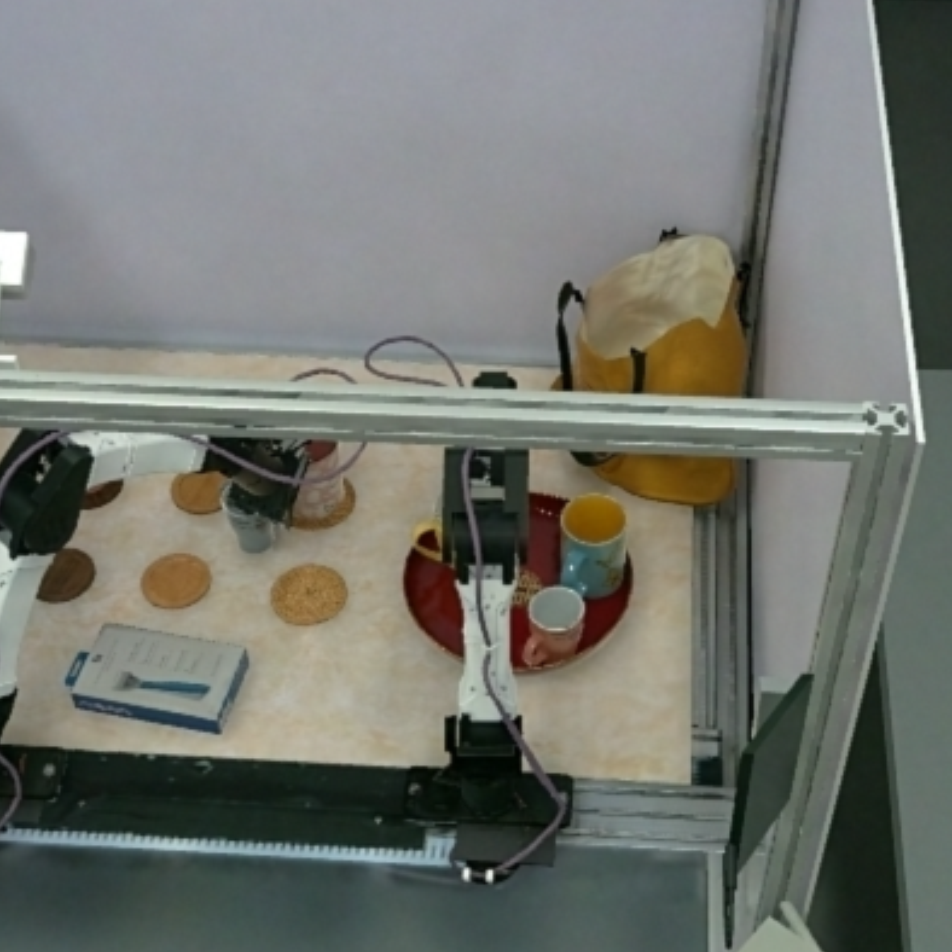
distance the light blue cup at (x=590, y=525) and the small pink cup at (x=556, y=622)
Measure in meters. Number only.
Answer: 0.15
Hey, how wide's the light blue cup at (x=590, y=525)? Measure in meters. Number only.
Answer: 0.08
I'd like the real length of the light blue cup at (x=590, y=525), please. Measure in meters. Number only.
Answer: 0.14
